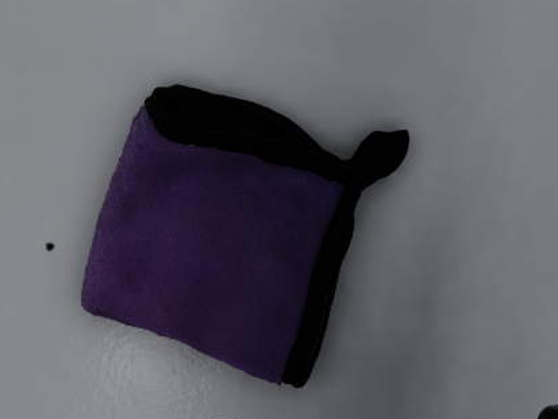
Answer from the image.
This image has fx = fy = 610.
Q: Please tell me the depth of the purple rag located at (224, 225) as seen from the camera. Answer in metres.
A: 0.264 metres
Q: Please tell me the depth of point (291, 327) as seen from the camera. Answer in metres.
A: 0.266 metres
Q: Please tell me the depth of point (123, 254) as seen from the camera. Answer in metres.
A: 0.262 metres
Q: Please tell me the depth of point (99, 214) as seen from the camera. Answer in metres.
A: 0.266 metres
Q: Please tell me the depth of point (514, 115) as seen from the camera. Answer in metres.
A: 0.309 metres
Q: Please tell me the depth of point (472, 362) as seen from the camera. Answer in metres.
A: 0.297 metres
